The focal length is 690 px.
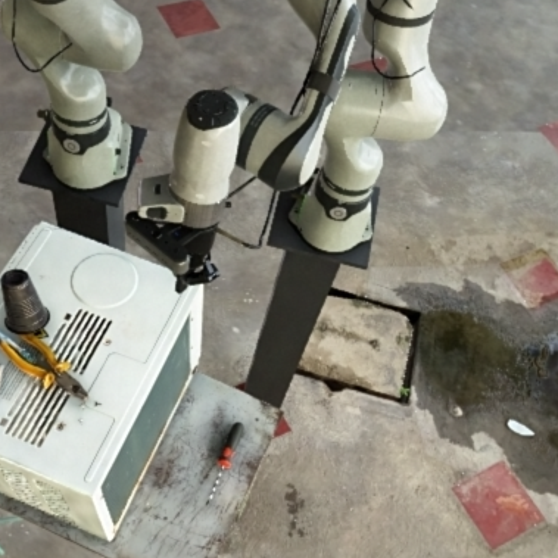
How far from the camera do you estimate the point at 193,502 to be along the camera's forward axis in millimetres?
1370

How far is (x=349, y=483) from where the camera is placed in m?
2.294

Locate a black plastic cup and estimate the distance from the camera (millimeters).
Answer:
(18, 287), 1119 millimeters

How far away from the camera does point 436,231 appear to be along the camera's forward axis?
3003 millimetres

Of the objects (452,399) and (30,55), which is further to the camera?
(452,399)

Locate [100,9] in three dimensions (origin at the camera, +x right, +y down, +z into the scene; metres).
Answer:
(-0.300, -0.443, 1.216)

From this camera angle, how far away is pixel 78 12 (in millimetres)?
1181

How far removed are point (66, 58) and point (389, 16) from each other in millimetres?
561

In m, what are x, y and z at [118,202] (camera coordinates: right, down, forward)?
(-0.353, -0.164, 1.534)

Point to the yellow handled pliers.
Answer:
(78,392)

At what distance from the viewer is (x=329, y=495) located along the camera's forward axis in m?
2.255

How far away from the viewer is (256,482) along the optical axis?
7.333ft

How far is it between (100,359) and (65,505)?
27.8 centimetres

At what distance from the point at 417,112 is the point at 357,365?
144.9 cm

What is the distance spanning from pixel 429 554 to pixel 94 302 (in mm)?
1534

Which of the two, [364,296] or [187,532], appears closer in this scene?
[187,532]

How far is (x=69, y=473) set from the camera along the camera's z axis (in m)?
1.057

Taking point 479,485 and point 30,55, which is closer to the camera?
point 30,55

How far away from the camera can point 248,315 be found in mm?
2616
